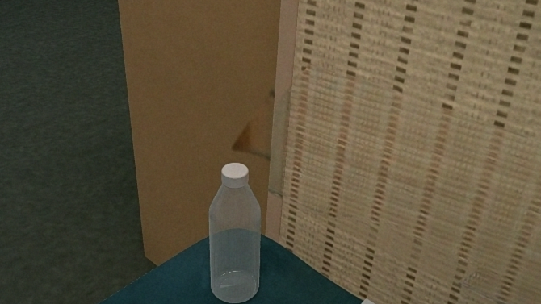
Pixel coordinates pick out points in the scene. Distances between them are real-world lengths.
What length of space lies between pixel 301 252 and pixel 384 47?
0.415 metres

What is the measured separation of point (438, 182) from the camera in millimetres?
822

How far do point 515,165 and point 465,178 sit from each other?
70 millimetres

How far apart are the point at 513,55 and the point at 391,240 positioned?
0.345 meters

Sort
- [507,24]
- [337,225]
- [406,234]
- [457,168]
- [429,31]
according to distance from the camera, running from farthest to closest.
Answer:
[337,225] → [406,234] → [457,168] → [429,31] → [507,24]

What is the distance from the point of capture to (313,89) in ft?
2.911

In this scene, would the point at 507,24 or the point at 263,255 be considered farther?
the point at 263,255

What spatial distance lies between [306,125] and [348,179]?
0.102m

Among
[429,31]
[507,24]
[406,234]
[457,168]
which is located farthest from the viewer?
[406,234]

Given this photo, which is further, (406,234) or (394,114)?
(406,234)

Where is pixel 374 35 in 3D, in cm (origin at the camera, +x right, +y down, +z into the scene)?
(13.4, -14.9, 78.9)

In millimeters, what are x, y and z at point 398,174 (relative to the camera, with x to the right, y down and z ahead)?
(179, 31, 858)

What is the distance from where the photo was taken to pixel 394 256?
36.50 inches

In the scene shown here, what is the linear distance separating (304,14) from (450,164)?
281 mm

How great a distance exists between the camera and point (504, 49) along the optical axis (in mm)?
692

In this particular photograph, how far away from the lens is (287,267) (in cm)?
78.7

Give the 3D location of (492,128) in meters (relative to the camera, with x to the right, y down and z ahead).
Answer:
(0.268, -0.028, 0.742)

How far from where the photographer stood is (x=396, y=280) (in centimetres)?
94.4

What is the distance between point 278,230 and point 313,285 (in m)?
0.303

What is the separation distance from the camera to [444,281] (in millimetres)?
888

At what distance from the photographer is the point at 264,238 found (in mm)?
832

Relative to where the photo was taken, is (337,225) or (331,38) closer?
(331,38)

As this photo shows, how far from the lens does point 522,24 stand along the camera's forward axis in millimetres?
668
